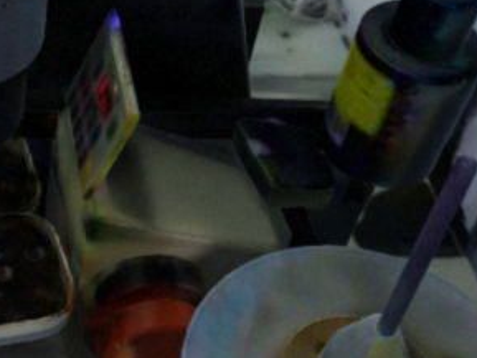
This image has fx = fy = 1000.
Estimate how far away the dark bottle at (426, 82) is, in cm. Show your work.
Real span: about 7.3 cm
Endpoints: (351, 45), (467, 103)
Span in the image = sqrt((467 - 351)^2 + (103 - 45)^2) = 130 px
Distance = focal length * real span / span in the image = 1000 * 7.3 / 130 = 56.2 cm
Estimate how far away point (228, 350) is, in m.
0.38
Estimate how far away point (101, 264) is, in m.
0.61
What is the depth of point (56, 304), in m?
0.59
